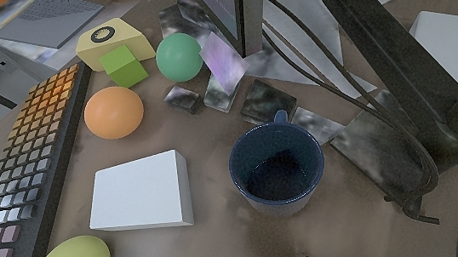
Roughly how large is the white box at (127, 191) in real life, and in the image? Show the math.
Real size ≈ 11.3 cm
Endpoints: (93, 194), (188, 187)
Apparent size = sqrt((188 - 93)^2 + (194 - 187)^2) = 95 px
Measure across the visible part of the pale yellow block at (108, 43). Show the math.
Real size ≈ 12.4 cm
Endpoints: (76, 52), (143, 35)
Apparent size = sqrt((143 - 76)^2 + (52 - 35)^2) = 69 px
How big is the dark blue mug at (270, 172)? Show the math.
Real size ≈ 8.1 cm
Endpoints: (245, 198), (310, 133)
Apparent size = sqrt((310 - 245)^2 + (198 - 133)^2) = 92 px
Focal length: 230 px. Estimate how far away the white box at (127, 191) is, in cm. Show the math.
Depth = focal length * real size / apparent size = 230 * 11.3 / 95 = 27.4 cm
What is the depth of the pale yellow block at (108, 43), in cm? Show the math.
Depth = focal length * real size / apparent size = 230 * 12.4 / 69 = 41.3 cm
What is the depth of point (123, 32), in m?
0.412
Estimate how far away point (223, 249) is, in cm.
25.7
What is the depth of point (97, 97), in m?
0.312
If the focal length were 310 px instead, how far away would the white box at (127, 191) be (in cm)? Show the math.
Depth = focal length * real size / apparent size = 310 * 11.3 / 95 = 36.9 cm
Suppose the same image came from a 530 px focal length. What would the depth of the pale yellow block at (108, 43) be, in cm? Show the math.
Depth = focal length * real size / apparent size = 530 * 12.4 / 69 = 95.2 cm
